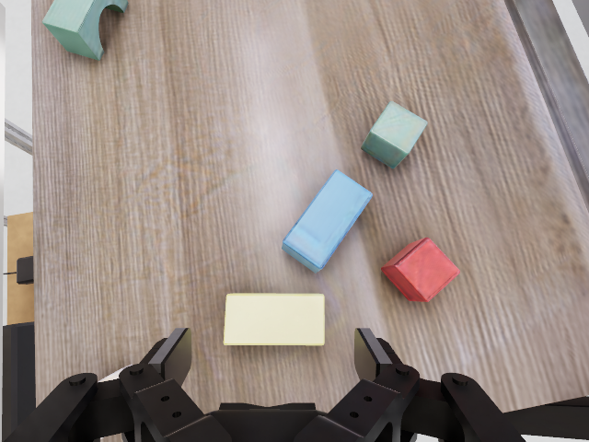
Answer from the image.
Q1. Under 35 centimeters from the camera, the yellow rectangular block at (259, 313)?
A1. Yes

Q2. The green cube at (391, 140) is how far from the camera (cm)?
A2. 22.0 centimeters

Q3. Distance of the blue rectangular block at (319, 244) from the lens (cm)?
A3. 20.0 centimeters

